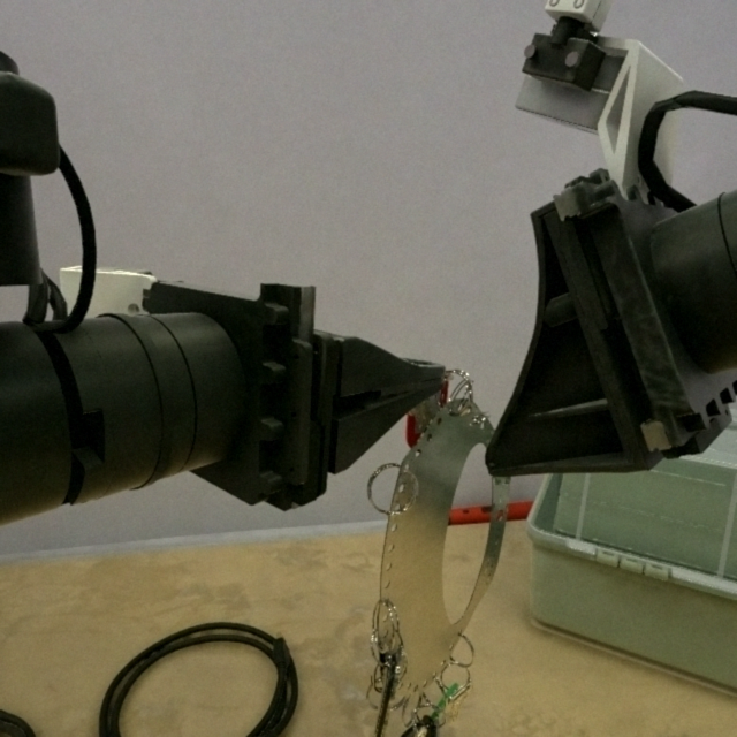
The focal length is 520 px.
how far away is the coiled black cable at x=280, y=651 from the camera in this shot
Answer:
0.462 m
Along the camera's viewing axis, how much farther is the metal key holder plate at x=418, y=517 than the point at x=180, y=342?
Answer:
0.087 m
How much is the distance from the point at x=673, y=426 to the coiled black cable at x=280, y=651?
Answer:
0.418 m
